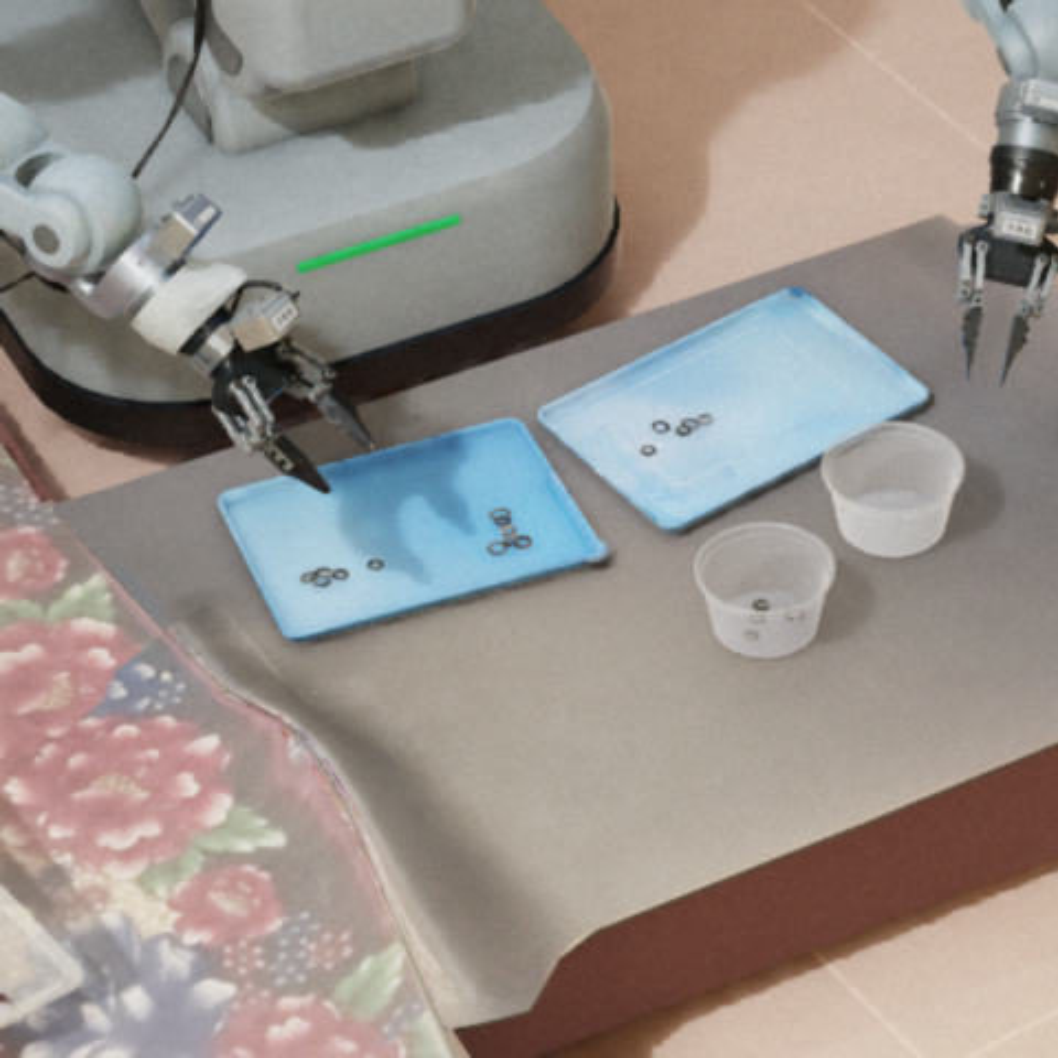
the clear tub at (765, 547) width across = 0.1 m
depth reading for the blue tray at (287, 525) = 4.7 m
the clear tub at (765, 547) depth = 4.6 m
